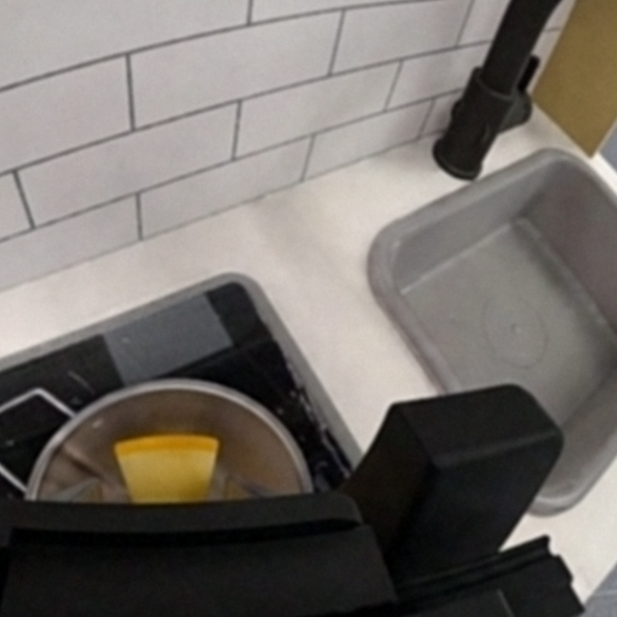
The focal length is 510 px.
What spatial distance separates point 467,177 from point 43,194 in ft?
0.837

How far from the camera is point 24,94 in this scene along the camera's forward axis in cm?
13.6

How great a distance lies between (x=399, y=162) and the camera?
1.027 ft

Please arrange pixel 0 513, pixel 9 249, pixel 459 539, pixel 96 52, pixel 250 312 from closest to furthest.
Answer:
pixel 0 513 < pixel 459 539 < pixel 96 52 < pixel 9 249 < pixel 250 312

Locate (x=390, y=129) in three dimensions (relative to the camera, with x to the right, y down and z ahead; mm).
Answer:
(54, -106, 297)

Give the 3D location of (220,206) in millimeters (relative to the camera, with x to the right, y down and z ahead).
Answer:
(-46, -53, 259)

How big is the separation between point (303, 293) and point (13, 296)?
0.462ft

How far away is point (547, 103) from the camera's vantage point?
0.383 meters

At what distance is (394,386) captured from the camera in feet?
0.779

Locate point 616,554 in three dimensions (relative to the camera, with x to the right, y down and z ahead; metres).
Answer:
(0.172, 0.131, 0.220)

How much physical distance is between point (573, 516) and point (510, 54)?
0.236 metres

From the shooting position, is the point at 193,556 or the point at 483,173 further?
the point at 483,173

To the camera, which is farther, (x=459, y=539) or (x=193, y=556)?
(x=459, y=539)

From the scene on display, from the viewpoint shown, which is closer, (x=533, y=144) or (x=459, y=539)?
(x=459, y=539)

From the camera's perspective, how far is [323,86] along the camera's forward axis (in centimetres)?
22.7

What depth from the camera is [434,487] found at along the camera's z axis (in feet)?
0.163

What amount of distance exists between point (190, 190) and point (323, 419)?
123mm

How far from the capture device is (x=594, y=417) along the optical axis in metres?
0.295

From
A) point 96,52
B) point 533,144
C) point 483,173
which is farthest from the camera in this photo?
point 533,144

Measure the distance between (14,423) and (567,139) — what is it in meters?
0.435

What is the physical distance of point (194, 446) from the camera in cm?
15.9

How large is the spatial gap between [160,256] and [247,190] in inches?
2.32

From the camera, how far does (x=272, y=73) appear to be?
0.654ft
